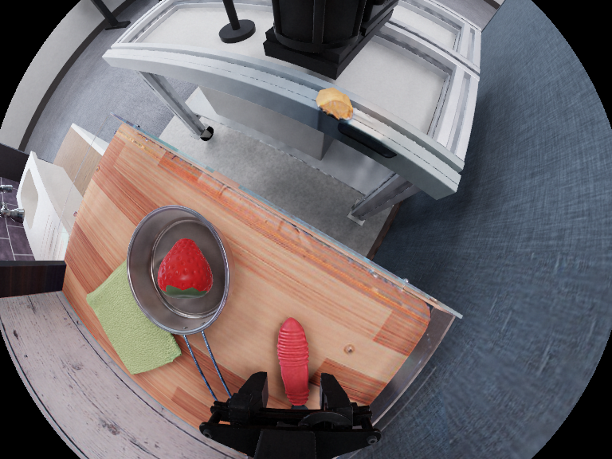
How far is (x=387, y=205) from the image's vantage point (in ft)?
1.35

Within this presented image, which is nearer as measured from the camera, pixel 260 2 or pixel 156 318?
pixel 156 318

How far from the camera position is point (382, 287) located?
164 mm

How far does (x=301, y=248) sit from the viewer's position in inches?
6.58

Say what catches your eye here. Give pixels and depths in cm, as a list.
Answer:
- silver metal pan (190,321): 15.4 cm
- red strawberry (189,282): 12.9 cm

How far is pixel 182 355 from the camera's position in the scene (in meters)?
0.16

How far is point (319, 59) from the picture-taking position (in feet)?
0.57

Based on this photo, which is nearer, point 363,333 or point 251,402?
point 251,402

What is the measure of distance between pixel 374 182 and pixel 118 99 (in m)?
1.43

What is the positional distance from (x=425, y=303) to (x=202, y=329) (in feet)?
0.58

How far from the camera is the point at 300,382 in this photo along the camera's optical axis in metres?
0.14

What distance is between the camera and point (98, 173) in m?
0.18

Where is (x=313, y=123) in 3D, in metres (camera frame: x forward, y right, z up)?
(0.219, 0.008, 0.113)

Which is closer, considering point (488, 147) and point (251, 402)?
point (251, 402)

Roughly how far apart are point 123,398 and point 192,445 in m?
0.09

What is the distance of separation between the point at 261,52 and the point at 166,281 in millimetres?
311

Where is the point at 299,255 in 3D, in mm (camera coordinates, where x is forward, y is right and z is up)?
(167, -5, -20)

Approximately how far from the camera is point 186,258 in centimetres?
13.5
